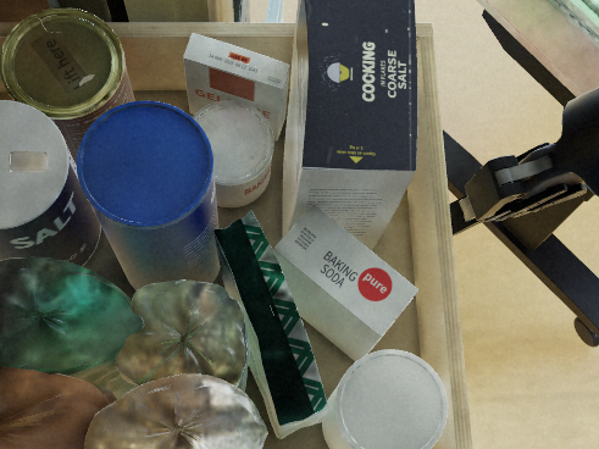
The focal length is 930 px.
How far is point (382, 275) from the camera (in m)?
0.593
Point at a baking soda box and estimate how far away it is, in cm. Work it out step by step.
Pixel: (347, 289)
Endpoints: (282, 239), (390, 328)
Size in the image = √((390 − 282)² + (328 − 239)²) = 140 px
True size ≈ 8.8 cm
Depth = focal length × true size ÷ size in the image = 930 × 8.8 ÷ 140 = 58.5 cm
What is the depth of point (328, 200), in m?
0.598
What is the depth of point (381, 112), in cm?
56.2
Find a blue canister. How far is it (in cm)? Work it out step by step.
Pixel: (123, 175)
Endpoints: (87, 200), (215, 187)
Size in the image = √((215 − 87)² + (200 − 187)²) = 129 px
True size ≈ 7.1 cm
Depth = focal length × true size ÷ size in the image = 930 × 7.1 ÷ 129 = 51.2 cm
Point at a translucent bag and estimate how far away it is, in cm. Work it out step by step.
Pixel: (200, 311)
Endpoints: (181, 374), (186, 280)
Size in the image = √((186 − 181)² + (374 − 280)²) = 94 px
True size ≈ 5.5 cm
Depth = focal length × true size ÷ size in the image = 930 × 5.5 ÷ 94 = 54.4 cm
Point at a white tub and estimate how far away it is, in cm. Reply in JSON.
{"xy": [400, 395], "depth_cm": 57.9}
